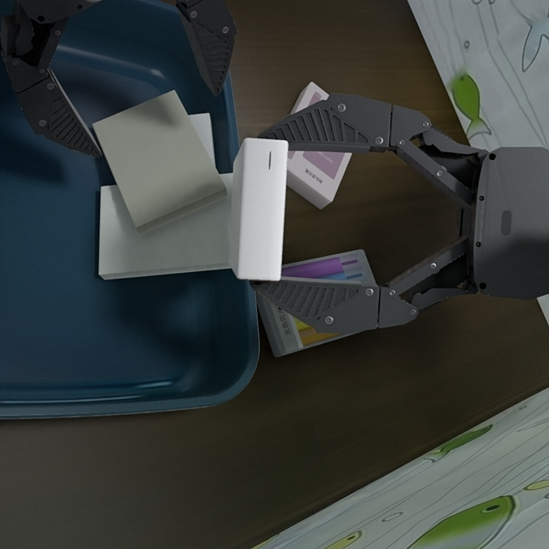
Measure the pale grey-green box @ column 177, row 181 to pixel column 516, row 73, straight line. -> Approx. 48.4 cm
Pixel column 8, row 200 vs pixel column 445, row 294, which is nearer the lens? -> Pixel column 445, row 294
From where this photo was taken, how far away is the pale grey-green box @ column 177, row 181? -> Approx. 50.1 cm
Farther one, pixel column 394, row 133 or pixel column 471, row 118? -> Pixel column 471, row 118
Between pixel column 240, row 354 and pixel column 516, row 73, what's closest to the camera? -> Pixel column 240, row 354
For this image, determine the depth of pixel column 223, row 315. -> Approx. 52.5 cm
What distance separates pixel column 445, row 294 from pixel column 8, row 200? -> Approx. 33.8 cm
From pixel column 471, row 118, how far is pixel column 223, row 315? -> Approx. 48.6 cm
